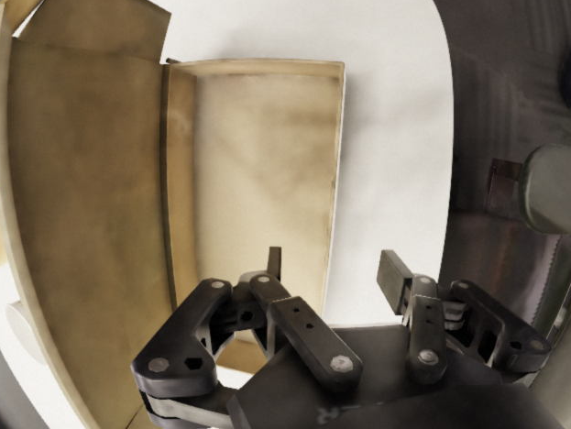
1. Let me know the depth of the spot at (x=148, y=180).
18.9 centimeters
2. camera to the spot at (x=323, y=300) distance pls
20.0 centimeters
3. Tell me how far into the scene the spot at (x=384, y=335) sits, measured from the camera.
8.9 centimeters
4. Judging by depth only, is the spot at (x=429, y=148) nearer to the viewer than the spot at (x=491, y=109)? Answer yes or no.
Yes
5. What distance separates the spot at (x=466, y=266) from the camera?
41.5 centimeters
6. What depth would a depth sensor at the camera report for the spot at (x=546, y=27)?
61.6 centimeters
